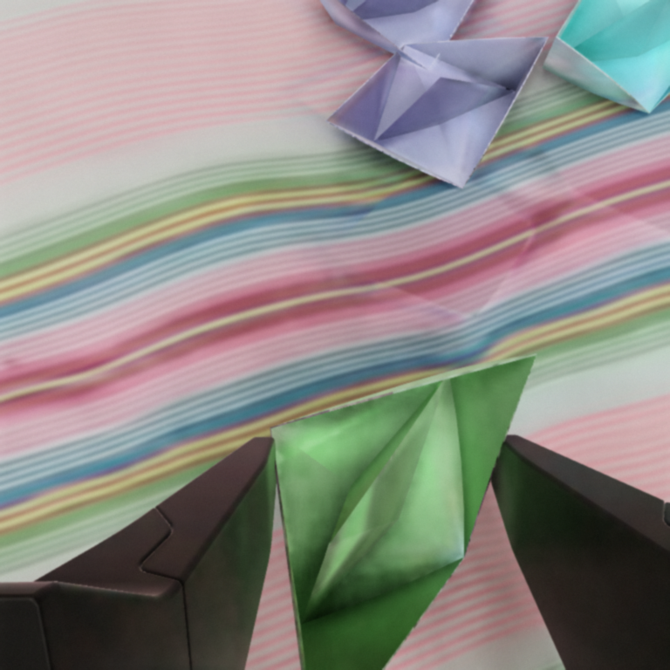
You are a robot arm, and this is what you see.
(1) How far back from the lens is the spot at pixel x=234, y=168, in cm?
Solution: 16.8
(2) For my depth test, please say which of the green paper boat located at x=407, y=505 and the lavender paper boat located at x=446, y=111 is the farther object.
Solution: lavender paper boat
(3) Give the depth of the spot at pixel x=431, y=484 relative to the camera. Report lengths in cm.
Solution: 11.5
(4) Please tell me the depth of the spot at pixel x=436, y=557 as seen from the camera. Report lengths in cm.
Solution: 11.4
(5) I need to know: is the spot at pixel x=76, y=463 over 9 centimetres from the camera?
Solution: yes
